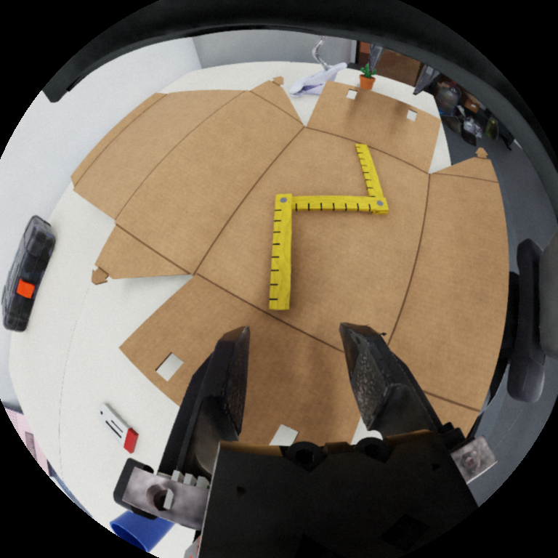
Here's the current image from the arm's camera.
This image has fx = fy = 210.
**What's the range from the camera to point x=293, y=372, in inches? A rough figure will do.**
roughly 5 inches

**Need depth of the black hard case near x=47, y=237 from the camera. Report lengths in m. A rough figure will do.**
roughly 0.23 meters

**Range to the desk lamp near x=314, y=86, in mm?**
roughly 261 millimeters

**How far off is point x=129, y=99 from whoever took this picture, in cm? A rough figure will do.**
roughly 35 centimeters

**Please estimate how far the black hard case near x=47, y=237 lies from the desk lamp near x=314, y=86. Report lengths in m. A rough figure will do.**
roughly 0.59 meters

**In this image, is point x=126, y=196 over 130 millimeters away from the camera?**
yes

